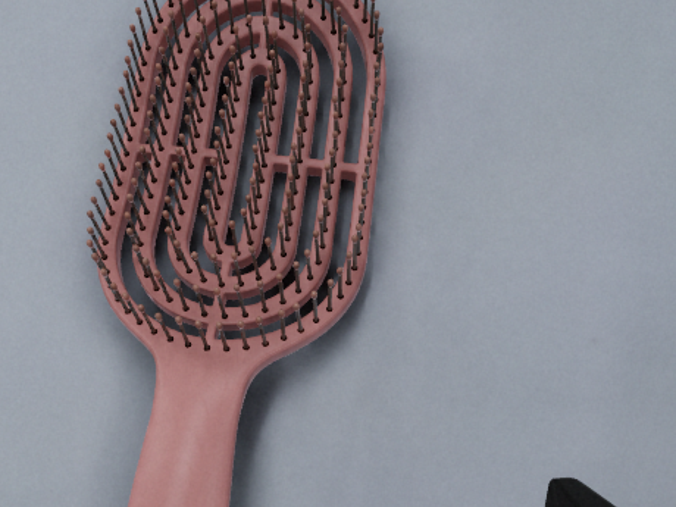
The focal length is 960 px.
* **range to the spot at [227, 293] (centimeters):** 24
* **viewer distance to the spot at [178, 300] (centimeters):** 24
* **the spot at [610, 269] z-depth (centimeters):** 26
